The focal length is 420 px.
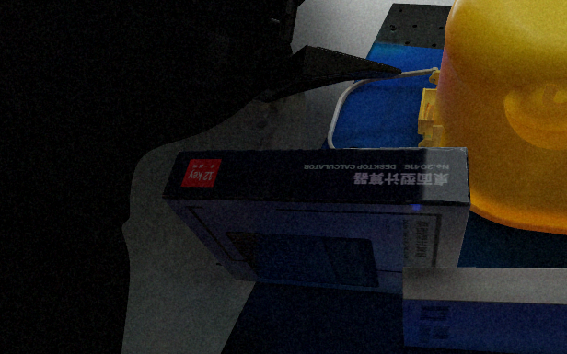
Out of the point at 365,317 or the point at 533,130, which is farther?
the point at 365,317

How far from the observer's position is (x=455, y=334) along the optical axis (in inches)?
10.15

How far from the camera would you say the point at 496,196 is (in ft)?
1.049

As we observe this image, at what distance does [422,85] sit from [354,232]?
0.826ft

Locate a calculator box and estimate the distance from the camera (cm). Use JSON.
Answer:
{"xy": [234, 215], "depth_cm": 25.9}

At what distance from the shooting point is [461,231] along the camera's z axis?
22.5 cm

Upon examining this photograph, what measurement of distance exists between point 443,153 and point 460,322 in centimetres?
9.9

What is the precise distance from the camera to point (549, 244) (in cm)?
31.4

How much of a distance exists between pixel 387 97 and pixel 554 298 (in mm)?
279

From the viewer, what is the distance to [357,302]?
32.4cm

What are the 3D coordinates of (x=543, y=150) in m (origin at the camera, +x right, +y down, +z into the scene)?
(0.166, -0.017, 0.267)

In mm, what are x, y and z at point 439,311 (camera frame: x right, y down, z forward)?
(86, 74, 227)

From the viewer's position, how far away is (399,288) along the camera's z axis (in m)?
0.309

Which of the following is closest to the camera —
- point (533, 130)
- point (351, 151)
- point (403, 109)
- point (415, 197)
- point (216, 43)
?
point (415, 197)

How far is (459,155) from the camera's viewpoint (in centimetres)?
22.0

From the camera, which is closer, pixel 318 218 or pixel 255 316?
pixel 318 218

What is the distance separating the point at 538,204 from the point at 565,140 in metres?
0.061

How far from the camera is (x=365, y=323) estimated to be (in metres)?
0.314
